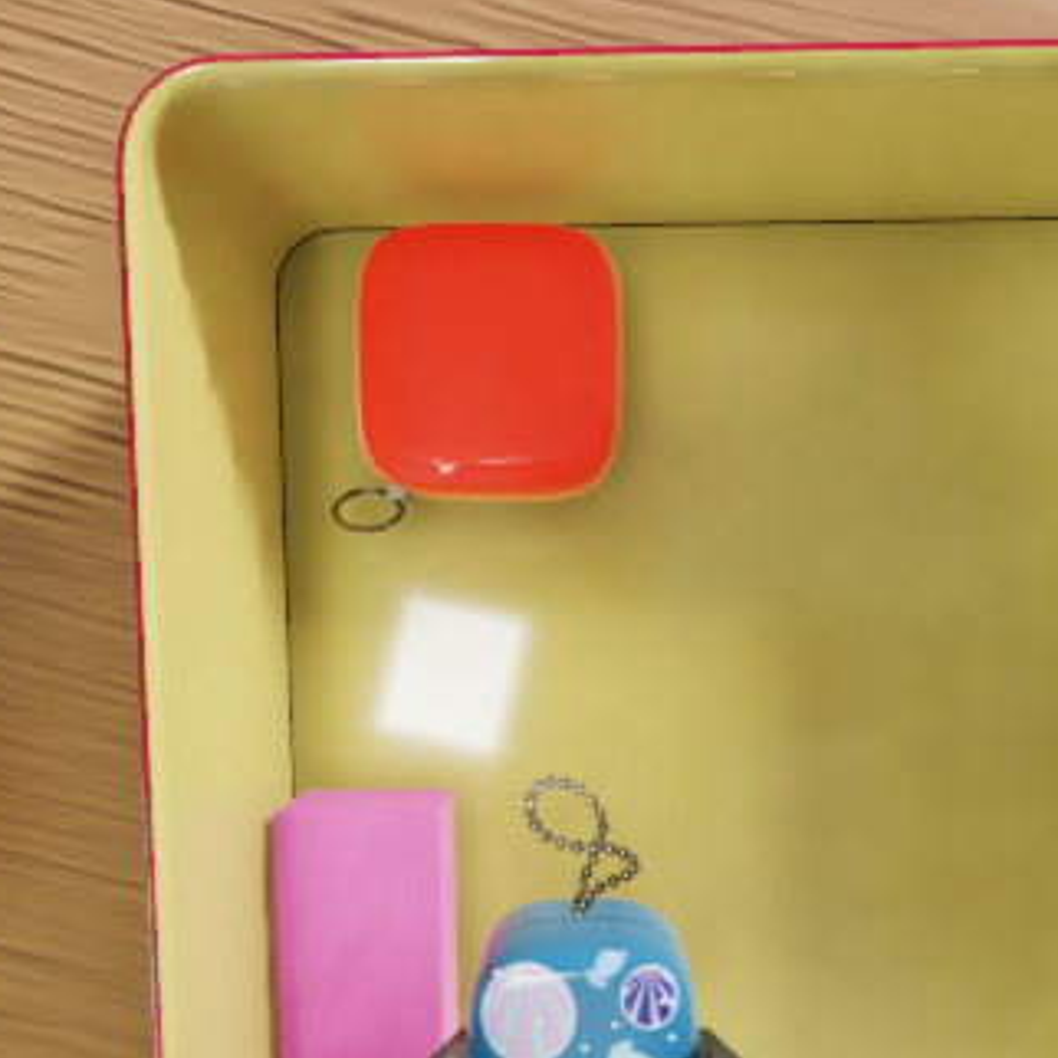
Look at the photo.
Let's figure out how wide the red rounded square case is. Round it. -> 2 inches
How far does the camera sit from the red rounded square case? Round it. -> 6 inches
